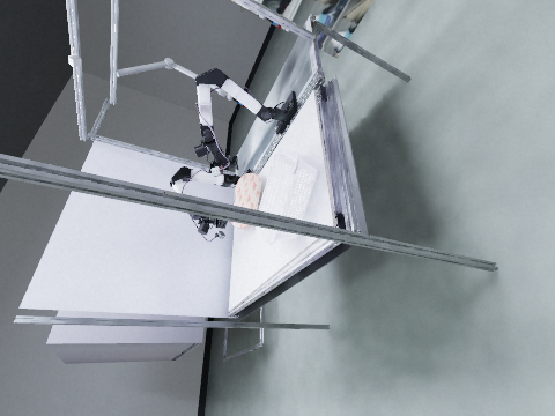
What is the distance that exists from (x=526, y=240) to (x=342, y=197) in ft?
2.47

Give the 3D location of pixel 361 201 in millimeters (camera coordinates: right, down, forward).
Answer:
(277, -20, 906)

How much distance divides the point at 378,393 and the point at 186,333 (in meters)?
1.59

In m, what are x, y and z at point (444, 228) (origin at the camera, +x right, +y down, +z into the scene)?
(0.834, 0.101, 1.334)

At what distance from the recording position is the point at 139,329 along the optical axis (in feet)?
7.69

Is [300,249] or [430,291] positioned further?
[430,291]

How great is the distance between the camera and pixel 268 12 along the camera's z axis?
1.31 meters

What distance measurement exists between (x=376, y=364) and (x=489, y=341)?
0.68 metres

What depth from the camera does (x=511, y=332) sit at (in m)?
0.98

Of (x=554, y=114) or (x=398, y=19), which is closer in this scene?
(x=554, y=114)

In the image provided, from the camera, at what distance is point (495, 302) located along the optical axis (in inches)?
41.49

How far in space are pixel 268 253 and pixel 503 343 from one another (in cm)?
100.7

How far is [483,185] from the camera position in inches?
46.95

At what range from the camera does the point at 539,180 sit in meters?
0.99

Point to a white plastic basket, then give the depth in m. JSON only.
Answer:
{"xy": [283, 156], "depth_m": 1.213}

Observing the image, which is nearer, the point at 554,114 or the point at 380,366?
the point at 554,114

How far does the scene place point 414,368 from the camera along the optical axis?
1.33 meters

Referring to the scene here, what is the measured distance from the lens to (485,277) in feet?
3.64
